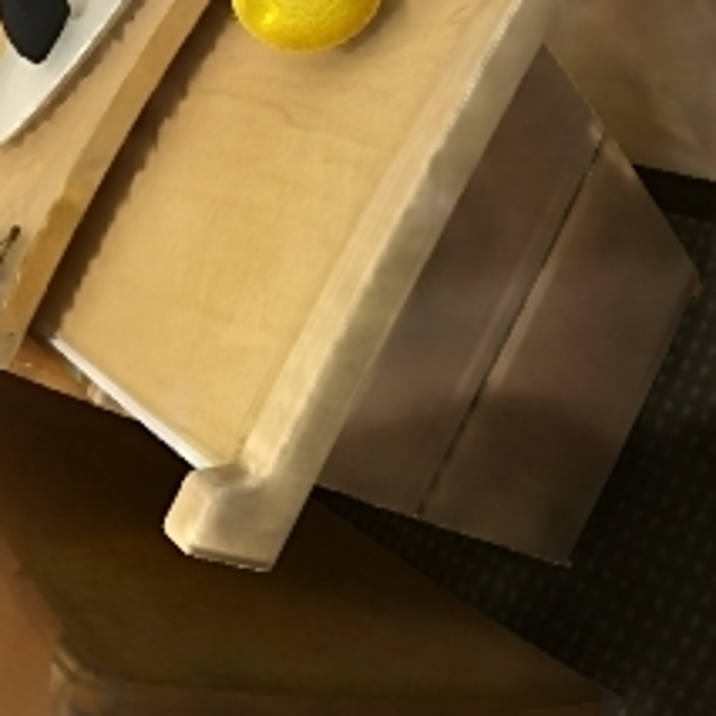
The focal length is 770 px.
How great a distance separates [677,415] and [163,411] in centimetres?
73.5

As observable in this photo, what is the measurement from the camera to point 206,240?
0.335 m

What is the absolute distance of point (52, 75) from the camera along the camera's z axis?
1.531ft

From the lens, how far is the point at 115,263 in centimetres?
38.8

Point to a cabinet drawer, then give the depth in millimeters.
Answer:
(529, 475), 719 millimeters

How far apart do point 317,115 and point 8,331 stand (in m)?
0.202

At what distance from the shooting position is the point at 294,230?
295 mm

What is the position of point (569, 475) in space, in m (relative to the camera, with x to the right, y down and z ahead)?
(0.221, 0.122, 0.772)

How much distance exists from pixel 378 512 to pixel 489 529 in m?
0.432

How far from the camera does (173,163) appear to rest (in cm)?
38.8

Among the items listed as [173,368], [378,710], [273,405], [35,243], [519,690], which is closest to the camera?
[273,405]

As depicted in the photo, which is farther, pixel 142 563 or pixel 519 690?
pixel 519 690

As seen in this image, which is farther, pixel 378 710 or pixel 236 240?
pixel 378 710

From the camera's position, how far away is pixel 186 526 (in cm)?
24.1

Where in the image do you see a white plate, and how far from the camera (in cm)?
[1, 102], 54.0 cm

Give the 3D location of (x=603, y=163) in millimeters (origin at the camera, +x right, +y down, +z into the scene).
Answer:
(218, -178, 650)

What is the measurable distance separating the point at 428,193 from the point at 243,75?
0.555 ft

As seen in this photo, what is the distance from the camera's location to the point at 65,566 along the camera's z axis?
38.1cm

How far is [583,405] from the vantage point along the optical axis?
29.39 inches
